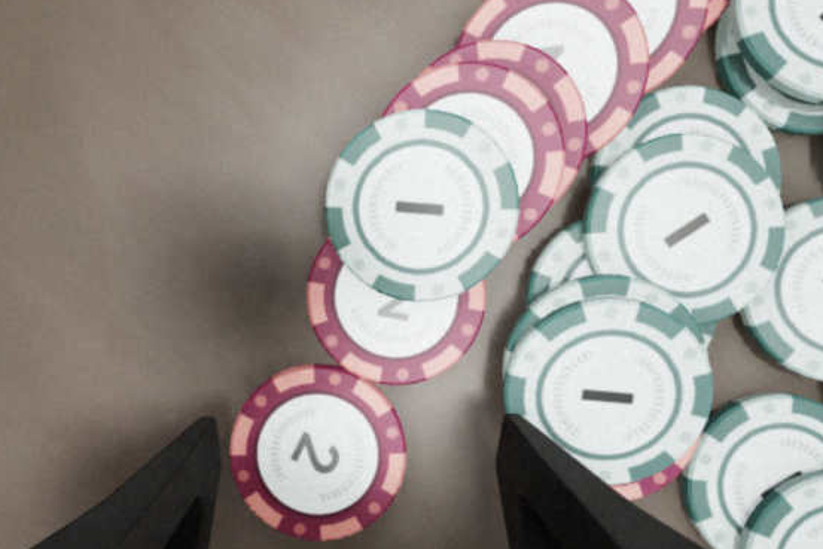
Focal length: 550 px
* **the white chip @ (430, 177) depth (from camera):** 0.11 m
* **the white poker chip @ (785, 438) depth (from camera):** 0.12 m
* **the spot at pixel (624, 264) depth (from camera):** 0.11 m
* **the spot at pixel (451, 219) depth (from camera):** 0.11 m
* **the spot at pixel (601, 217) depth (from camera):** 0.11 m
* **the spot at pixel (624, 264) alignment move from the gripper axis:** right: 0.05 m and up: 0.03 m
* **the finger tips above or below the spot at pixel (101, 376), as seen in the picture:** below
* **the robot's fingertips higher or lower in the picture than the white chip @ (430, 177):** lower
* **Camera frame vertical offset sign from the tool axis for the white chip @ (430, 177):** up
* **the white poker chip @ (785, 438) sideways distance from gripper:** right: 0.09 m
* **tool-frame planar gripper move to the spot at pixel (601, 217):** right: 0.05 m and up: 0.04 m
